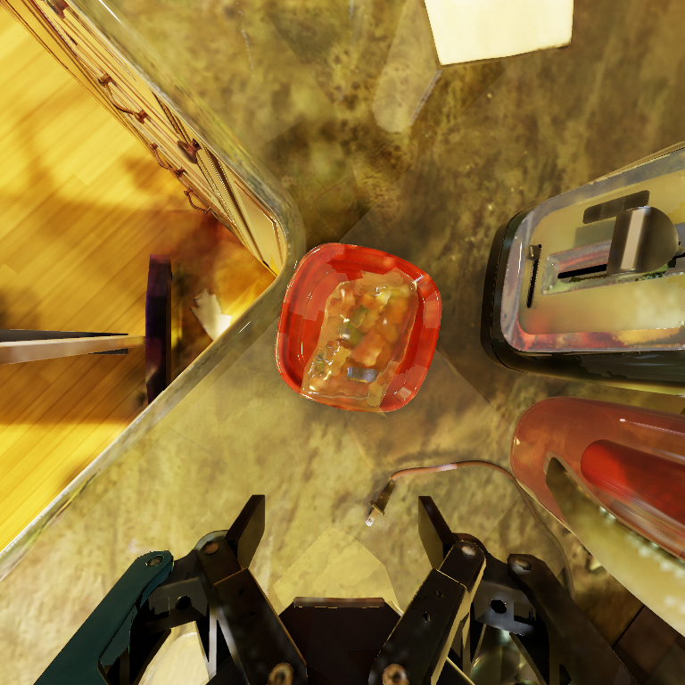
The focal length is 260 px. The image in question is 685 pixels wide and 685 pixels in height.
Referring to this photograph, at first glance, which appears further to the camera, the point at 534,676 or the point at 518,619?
the point at 534,676

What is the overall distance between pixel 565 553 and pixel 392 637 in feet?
1.331

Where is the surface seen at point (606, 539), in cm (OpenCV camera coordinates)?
(15.1, 11.2, 14.8)

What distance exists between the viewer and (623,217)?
15.0cm

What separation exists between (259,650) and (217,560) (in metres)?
0.042

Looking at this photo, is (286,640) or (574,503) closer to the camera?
(286,640)

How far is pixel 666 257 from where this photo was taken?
14.7 cm

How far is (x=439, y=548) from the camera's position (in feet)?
0.372

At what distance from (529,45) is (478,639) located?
0.480m

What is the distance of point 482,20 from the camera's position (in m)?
0.265

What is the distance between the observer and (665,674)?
31.1 centimetres

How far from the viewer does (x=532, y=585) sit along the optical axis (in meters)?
0.088

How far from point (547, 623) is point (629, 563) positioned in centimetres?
11.0

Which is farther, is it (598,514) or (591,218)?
(591,218)

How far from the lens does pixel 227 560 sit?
96 millimetres

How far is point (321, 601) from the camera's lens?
0.084 metres

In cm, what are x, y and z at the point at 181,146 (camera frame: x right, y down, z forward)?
(-21.2, -25.8, 34.3)
